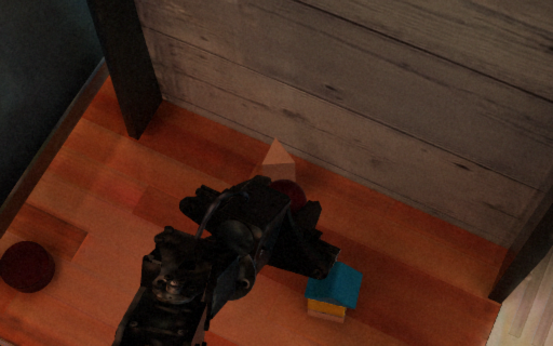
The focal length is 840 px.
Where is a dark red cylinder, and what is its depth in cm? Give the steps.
Pixel: (37, 262)
Edge pixels: (8, 248), (46, 286)
Size in pixels = √((46 - 8)² + (286 - 248)²) = 54 px
Physical size ≈ 4.3 cm
Depth = focal length × physical size / size in pixels = 840 × 4.3 / 54 = 66.9 cm
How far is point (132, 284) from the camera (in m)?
0.690
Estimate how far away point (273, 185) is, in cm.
55.6
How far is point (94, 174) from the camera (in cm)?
73.1
